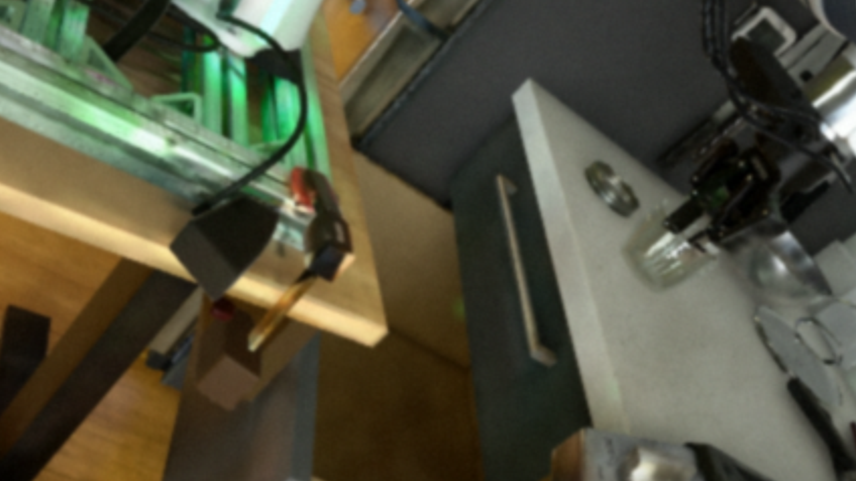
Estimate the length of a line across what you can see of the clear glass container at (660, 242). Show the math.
Actual size ≈ 7.9 cm
Edges: (642, 216), (689, 282)
Size in pixels = √((689 − 642)² + (282 − 216)²) = 81 px
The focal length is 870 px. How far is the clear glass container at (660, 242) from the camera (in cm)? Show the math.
Distance from the camera = focal length × actual size ÷ size in pixels = 870 × 7.9 ÷ 81 = 84.9 cm
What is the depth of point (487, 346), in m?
1.052
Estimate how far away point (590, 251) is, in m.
0.985
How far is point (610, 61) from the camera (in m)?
1.260
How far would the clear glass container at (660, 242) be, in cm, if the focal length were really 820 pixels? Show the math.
Distance from the camera = focal length × actual size ÷ size in pixels = 820 × 7.9 ÷ 81 = 80.0 cm
